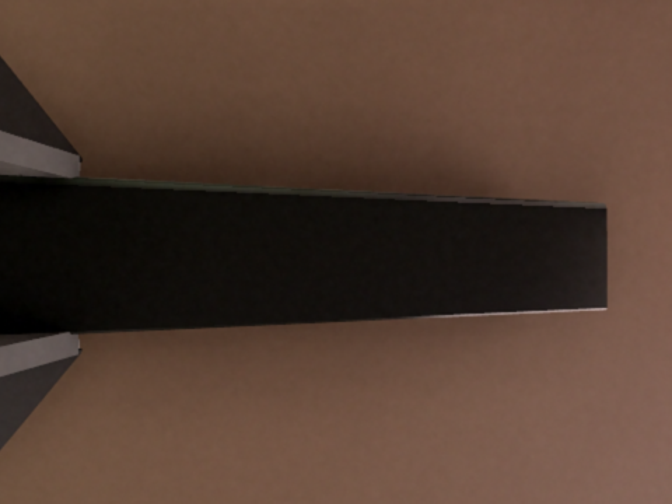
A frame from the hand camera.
Q: Is pixel (566, 483) further back in the scene than pixel (227, 200)? Yes or no?
A: Yes.
Q: Which sits in front relative to the camera, pixel (91, 373) or pixel (576, 430)? Answer in a sentence.
A: Checking pixel (91, 373) against pixel (576, 430), the one with less depth is pixel (91, 373).
Q: Under 11 centimeters from the camera, pixel (462, 478)? Yes or no?
A: No.
